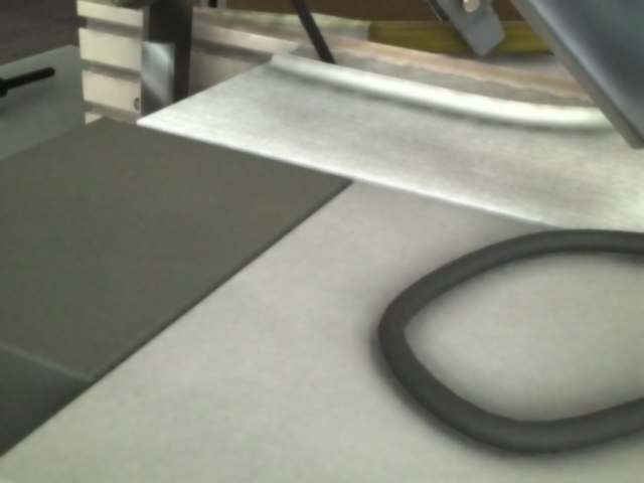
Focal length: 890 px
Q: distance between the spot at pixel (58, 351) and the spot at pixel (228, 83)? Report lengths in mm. I get 183mm.
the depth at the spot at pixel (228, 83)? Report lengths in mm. 343mm, roughly.
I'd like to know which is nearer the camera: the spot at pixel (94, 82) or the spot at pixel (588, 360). the spot at pixel (588, 360)
